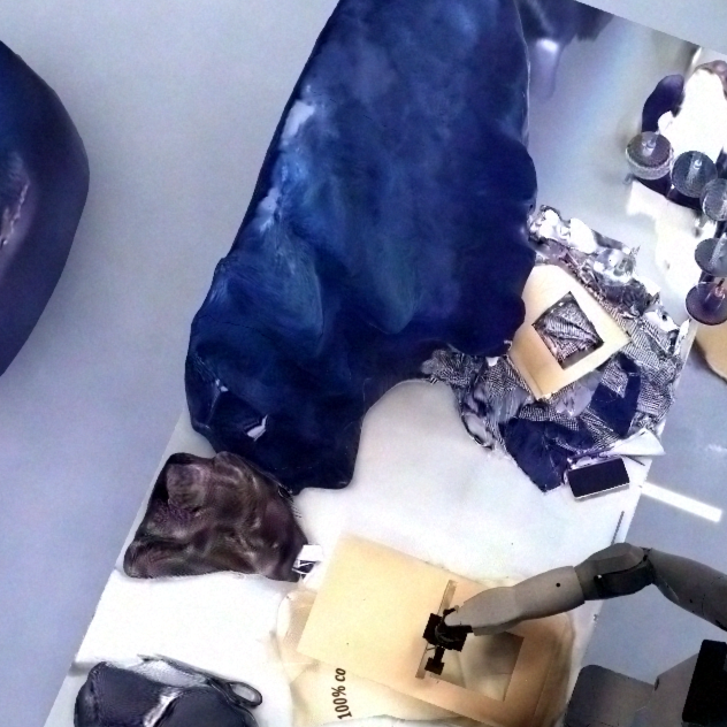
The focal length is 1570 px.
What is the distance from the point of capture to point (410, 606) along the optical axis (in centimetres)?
395.4

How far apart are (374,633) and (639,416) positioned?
3.055 ft

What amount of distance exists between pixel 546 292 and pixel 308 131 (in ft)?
2.43

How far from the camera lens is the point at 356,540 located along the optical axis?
13.114 ft

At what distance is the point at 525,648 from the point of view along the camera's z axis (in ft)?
12.94

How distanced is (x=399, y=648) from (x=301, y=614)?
26.6 cm

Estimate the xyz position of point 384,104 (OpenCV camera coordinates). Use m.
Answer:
(0.054, -0.663, 4.048)

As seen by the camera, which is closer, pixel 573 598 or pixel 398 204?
pixel 573 598

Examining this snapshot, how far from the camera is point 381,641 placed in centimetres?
392.0

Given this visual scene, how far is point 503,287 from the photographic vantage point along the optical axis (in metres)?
3.99

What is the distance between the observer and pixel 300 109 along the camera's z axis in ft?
13.11

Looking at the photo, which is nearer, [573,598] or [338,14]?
[573,598]

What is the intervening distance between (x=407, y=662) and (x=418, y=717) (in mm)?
147

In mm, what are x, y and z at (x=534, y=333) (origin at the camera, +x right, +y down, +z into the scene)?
(441, -78, 4061)

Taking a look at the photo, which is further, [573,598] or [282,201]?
[282,201]

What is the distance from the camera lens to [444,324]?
3.97m

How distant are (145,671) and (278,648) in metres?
0.34

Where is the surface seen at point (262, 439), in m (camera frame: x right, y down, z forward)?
(-0.256, 0.195, 3.984)

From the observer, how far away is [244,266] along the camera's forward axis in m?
3.96

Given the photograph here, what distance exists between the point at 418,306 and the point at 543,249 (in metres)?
0.44

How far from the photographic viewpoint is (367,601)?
395.0cm
